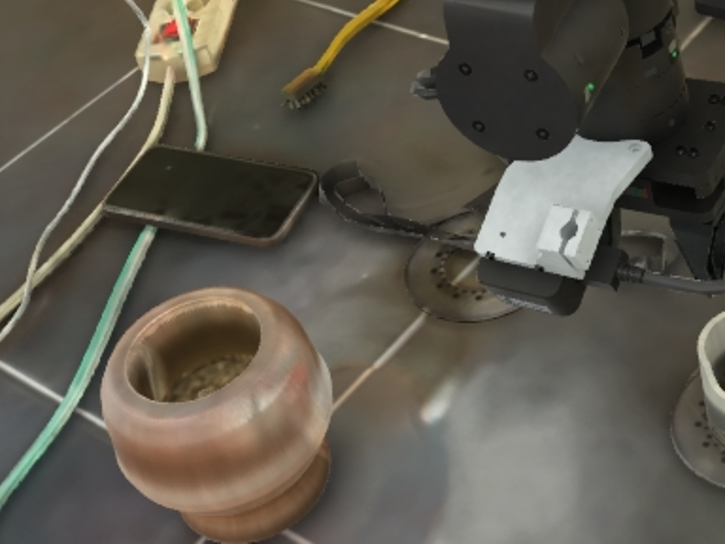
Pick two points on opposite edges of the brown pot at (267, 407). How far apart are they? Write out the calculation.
Real size ≈ 11.3 cm
Opposite edges: (103, 415), (329, 415)
Size in pixels = 329 - 103 = 226 px
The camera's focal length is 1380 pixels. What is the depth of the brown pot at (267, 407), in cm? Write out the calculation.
Depth = focal length · real size / size in pixels = 1380 · 11.3 / 226 = 69.0 cm
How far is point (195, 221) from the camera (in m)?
0.946
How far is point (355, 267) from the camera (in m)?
0.903
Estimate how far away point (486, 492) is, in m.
0.746
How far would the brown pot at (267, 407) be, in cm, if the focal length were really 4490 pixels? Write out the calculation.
Depth = focal length · real size / size in pixels = 4490 · 11.3 / 226 = 224.5 cm
